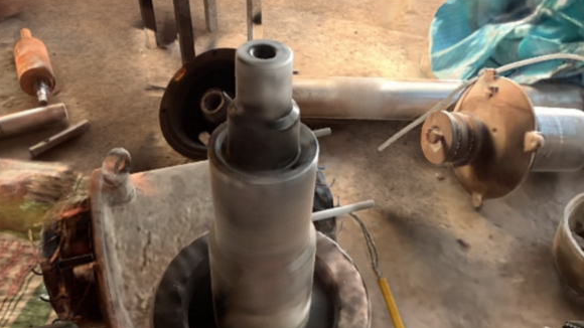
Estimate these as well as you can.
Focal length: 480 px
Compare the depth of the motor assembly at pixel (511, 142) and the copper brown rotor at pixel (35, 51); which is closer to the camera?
motor assembly
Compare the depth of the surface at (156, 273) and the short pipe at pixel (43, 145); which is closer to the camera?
surface at (156, 273)
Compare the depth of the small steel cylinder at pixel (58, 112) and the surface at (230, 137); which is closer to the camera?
surface at (230, 137)
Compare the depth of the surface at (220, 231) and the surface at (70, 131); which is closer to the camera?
surface at (220, 231)
